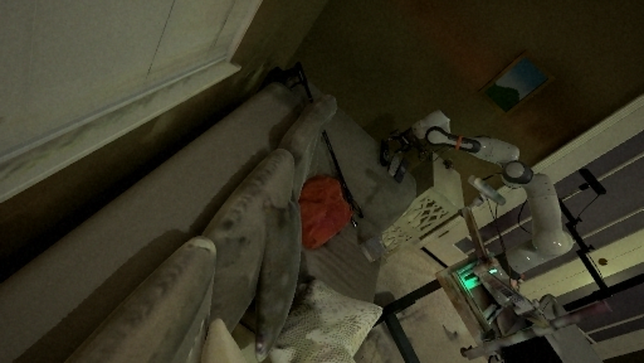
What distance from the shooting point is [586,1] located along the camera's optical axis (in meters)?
1.74

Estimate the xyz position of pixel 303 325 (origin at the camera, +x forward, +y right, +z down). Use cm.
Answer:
(117.9, -6.4, 50.4)

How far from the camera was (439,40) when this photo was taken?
6.613ft

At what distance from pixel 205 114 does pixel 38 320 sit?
0.98m

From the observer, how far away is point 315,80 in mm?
2354

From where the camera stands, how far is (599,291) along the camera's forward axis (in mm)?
1551

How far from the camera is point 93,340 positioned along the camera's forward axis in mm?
541

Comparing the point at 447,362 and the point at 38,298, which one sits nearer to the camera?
the point at 38,298

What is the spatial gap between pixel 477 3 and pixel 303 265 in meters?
1.69

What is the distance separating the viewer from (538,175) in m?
1.48

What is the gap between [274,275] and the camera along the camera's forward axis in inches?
40.06

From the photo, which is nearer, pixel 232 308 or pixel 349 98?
pixel 232 308

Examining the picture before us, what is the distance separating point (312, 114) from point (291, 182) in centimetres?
35.3

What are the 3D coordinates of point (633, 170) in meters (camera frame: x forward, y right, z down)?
(2.102, 1.942, -0.067)

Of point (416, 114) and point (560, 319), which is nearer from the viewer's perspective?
point (560, 319)

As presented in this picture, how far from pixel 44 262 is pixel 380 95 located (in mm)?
2005

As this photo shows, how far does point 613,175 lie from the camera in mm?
2150
